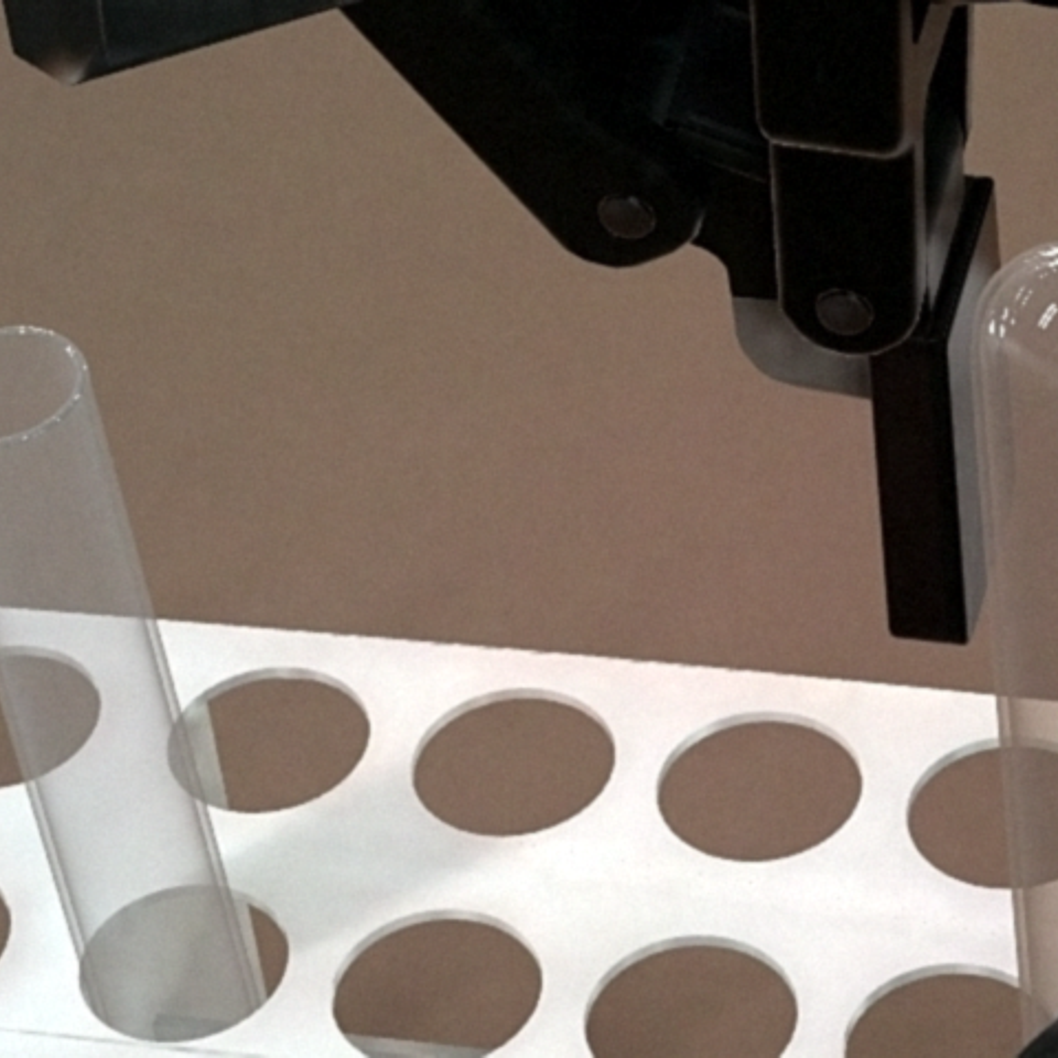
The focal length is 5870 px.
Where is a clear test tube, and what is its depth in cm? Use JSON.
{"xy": [95, 649], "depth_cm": 60.1}
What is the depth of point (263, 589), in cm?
82.4
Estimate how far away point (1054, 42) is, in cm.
89.8
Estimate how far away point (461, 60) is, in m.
0.472
